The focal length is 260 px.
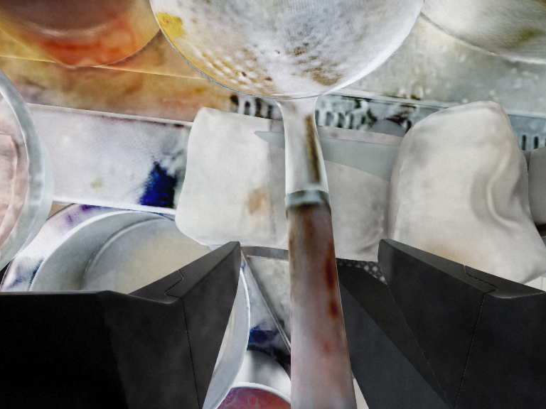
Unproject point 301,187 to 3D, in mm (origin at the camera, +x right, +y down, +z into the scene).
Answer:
(19, -11, 161)

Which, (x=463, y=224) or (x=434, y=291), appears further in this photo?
(x=463, y=224)

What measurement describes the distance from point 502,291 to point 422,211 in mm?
107

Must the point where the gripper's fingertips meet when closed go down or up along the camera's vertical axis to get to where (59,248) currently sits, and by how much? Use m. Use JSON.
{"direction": "down", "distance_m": 0.034}

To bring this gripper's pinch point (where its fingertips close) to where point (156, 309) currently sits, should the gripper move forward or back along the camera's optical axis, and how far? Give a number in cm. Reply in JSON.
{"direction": "back", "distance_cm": 6.1}

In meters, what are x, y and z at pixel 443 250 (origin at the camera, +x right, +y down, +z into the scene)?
(0.104, 0.028, 0.153)

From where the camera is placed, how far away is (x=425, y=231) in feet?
0.51

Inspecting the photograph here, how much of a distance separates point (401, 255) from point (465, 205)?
0.319 feet

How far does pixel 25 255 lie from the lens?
1.042 feet

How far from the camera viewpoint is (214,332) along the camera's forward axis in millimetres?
79

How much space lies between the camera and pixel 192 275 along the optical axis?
7.3cm

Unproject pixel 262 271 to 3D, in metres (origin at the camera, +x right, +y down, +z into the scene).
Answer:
(-0.017, 0.124, 0.477)

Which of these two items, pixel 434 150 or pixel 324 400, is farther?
pixel 434 150

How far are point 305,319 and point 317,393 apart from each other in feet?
0.10

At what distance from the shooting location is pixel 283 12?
27.4cm

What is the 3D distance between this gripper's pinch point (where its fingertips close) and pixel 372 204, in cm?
11.0

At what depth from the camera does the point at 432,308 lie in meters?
0.07

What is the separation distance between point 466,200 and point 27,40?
38.7 centimetres

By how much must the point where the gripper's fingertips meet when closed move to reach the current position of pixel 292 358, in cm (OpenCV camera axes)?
(-0.6, 5.6, 1.7)

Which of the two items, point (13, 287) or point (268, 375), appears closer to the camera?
point (13, 287)

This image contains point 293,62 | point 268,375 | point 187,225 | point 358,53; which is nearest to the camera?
point 187,225

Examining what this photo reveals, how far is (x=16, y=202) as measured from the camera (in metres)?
0.17

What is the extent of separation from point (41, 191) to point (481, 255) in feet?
0.88

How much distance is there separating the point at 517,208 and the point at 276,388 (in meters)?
0.36

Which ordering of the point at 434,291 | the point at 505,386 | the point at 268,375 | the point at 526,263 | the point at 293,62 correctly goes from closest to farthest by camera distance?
the point at 505,386
the point at 434,291
the point at 526,263
the point at 293,62
the point at 268,375

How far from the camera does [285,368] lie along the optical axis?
1.533 feet

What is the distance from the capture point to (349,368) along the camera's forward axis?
0.12m
